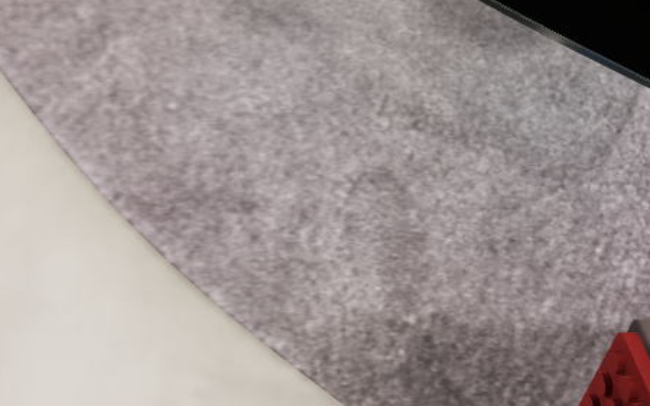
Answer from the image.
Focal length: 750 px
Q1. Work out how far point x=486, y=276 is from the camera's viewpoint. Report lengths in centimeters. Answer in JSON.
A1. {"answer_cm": 97.3}

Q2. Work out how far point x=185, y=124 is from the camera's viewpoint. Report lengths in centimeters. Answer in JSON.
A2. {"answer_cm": 95.4}

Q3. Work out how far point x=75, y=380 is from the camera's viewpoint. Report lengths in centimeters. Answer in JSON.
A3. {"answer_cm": 92.3}

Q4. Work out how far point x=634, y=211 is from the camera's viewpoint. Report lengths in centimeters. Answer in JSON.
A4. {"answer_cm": 99.6}

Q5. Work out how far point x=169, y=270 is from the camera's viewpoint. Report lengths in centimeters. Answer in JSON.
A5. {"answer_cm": 94.4}

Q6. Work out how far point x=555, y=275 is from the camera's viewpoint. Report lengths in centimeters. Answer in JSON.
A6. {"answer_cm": 98.1}

